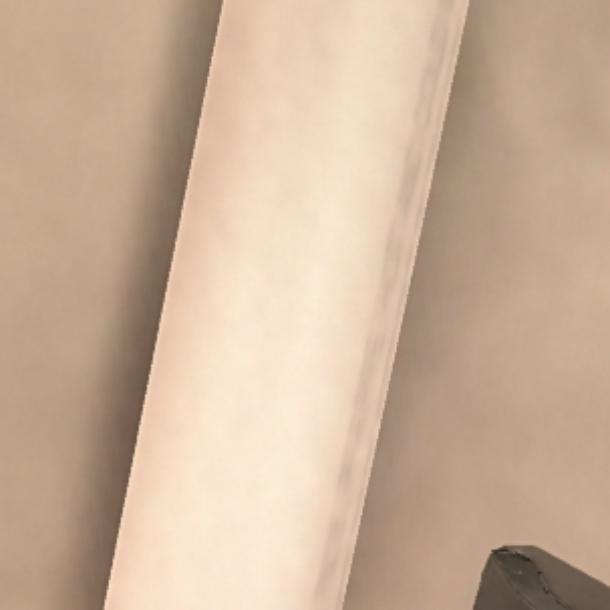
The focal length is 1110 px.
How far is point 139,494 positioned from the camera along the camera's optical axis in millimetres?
139

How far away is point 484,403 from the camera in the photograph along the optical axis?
176 mm

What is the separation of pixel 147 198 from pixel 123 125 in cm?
1.1

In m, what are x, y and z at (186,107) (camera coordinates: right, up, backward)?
(-0.017, 0.028, -0.161)

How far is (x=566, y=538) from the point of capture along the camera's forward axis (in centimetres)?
18.0

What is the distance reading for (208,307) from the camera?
136 millimetres

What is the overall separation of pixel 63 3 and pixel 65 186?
0.025m

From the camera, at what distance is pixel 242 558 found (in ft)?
0.433

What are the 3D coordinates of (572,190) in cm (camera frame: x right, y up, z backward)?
(4.1, 1.7, -18.0)

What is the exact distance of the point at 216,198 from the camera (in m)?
0.138

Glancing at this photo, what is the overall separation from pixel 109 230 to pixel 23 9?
0.032m

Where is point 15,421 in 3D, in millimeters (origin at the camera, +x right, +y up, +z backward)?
(-41, -16, -154)

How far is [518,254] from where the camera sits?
0.177 metres

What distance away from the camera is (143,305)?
0.160 meters

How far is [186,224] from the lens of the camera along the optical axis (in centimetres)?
14.3
